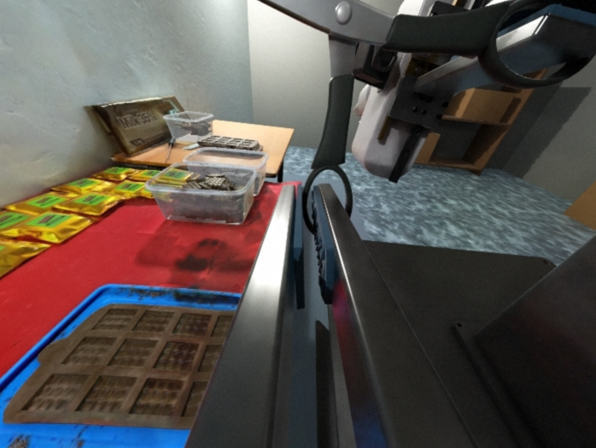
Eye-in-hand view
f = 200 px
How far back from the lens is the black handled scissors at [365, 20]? 6.1 cm
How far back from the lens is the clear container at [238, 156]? 58.3 cm
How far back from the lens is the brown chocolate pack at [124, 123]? 61.0 cm
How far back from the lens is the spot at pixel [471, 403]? 23.8 cm
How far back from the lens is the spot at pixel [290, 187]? 8.7 cm
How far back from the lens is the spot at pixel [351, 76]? 6.8 cm
